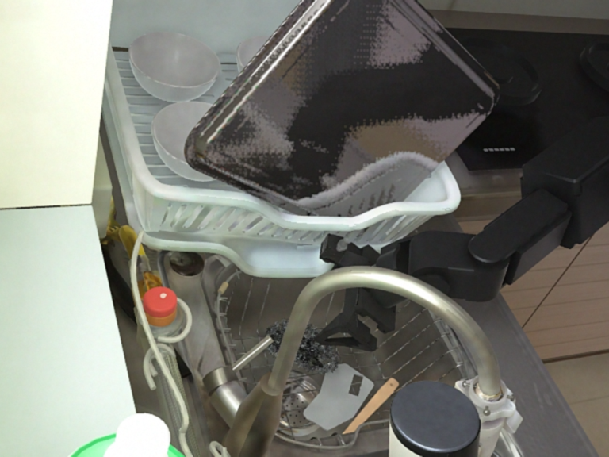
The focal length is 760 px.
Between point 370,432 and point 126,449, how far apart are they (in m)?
0.601

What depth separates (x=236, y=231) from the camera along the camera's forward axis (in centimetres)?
99.4

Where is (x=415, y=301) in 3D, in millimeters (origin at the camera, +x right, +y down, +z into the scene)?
(85, 55, 578)

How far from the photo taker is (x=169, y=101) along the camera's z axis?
112.9cm

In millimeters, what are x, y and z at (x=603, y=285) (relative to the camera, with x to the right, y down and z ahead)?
(669, 127, 1719)

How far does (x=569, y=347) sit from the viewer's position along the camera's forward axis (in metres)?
1.935

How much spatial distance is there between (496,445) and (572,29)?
118.1 centimetres

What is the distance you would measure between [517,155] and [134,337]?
0.778 metres

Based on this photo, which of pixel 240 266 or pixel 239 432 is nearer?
pixel 239 432

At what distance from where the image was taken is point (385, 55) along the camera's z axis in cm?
83.2

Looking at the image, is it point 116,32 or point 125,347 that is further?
point 116,32

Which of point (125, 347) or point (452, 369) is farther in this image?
point (452, 369)

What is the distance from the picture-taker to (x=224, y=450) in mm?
771

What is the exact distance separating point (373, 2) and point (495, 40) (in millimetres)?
880

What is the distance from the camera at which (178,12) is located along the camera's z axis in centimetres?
122.6

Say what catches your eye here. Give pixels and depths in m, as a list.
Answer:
- bowl (180,76): 1.192 m
- tap (475,415): 0.565 m
- gray steel wool scrubber (306,348): 1.056 m
- wire drainer basket (450,332): 1.020 m

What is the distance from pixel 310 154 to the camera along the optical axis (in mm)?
885

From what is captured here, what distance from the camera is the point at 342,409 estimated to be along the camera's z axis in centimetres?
103.1
